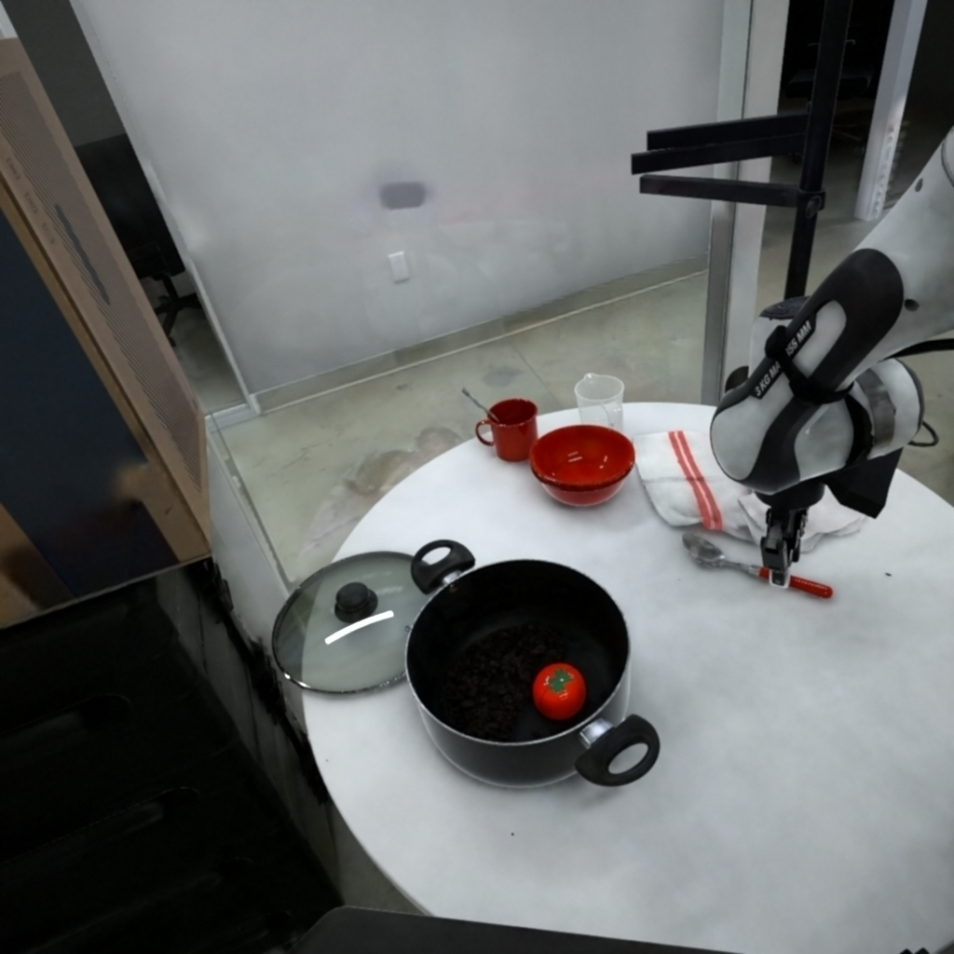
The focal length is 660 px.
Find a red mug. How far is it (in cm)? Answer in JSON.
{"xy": [524, 425], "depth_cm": 109.9}
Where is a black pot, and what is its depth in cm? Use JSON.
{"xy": [603, 634], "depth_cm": 80.3}
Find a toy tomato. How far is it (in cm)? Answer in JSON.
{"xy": [569, 693], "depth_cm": 72.7}
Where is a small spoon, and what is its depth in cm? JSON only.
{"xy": [709, 558], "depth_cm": 90.4}
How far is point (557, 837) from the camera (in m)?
0.654
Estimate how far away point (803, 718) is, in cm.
71.0
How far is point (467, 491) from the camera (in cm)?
110.4
